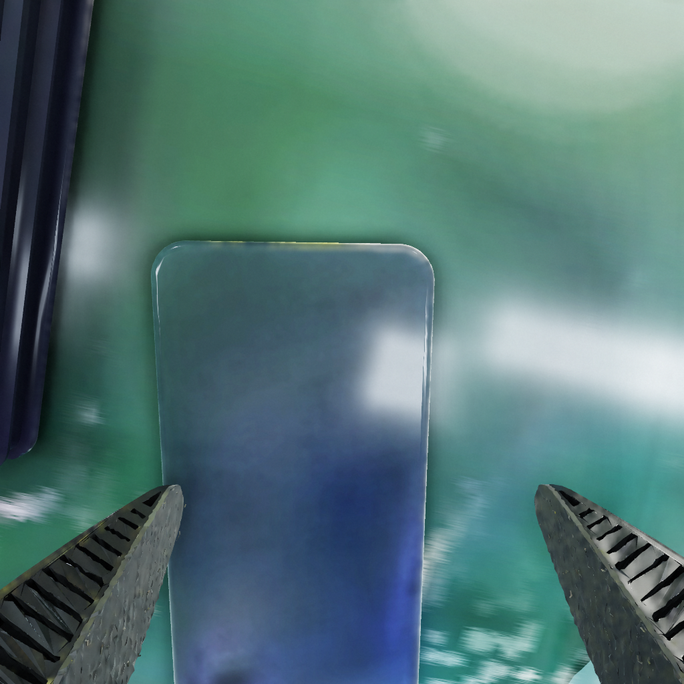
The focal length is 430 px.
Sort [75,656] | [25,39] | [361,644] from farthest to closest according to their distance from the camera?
[361,644]
[25,39]
[75,656]

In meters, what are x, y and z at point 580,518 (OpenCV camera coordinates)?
(0.054, 0.040, 0.097)

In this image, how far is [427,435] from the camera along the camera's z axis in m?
0.124

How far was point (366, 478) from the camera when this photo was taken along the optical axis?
0.124m

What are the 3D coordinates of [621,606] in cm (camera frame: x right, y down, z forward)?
(5.3, 5.0, 8.0)

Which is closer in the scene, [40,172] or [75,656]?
[75,656]

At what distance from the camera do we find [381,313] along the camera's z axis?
11.7cm

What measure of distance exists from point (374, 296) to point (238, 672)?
12.4cm

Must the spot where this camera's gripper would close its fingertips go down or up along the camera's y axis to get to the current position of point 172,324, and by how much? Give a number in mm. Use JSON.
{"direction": "up", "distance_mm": 34}

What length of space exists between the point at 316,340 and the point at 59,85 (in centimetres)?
9.3

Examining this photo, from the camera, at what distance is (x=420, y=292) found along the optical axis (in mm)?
116

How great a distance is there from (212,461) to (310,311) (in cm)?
5.2

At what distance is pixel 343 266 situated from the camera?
115 millimetres

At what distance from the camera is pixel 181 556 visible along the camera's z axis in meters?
0.128

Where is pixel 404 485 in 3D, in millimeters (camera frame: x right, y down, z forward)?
(18, 42, 125)

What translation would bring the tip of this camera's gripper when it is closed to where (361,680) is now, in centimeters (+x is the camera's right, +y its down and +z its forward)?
(0.2, 7.7, 0.6)

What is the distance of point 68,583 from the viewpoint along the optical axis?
84 mm

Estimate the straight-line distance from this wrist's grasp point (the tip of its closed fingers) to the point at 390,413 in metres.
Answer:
0.014

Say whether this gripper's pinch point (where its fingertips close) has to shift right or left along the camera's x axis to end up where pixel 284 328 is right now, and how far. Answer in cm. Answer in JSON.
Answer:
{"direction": "left", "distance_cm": 2.0}

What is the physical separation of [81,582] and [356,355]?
0.078 meters

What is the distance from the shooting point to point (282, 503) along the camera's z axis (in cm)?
12.5

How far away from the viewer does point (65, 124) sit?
0.112 meters

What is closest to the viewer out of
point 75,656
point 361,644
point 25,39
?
point 75,656

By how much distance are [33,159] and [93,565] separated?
9.4 centimetres

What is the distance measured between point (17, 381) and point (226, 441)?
6.0cm

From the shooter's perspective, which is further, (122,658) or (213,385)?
(213,385)

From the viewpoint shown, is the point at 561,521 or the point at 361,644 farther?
the point at 361,644
